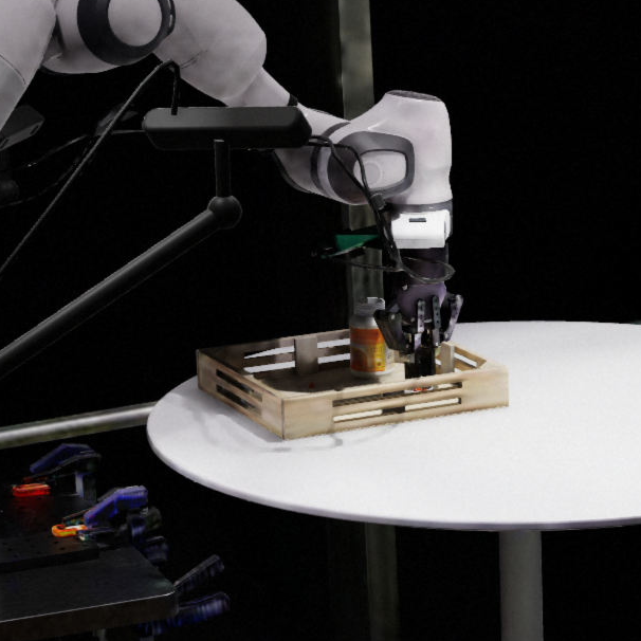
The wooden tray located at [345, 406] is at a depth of 3.26 metres.
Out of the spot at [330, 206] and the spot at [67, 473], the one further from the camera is the spot at [330, 206].
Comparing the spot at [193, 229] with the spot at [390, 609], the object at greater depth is the spot at [390, 609].
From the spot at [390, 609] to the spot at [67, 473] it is 1.14 metres.
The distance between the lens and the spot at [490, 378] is 3.34 metres.
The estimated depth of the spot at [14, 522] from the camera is 3.04 metres.
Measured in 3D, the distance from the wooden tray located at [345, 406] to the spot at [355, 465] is 0.15 metres.
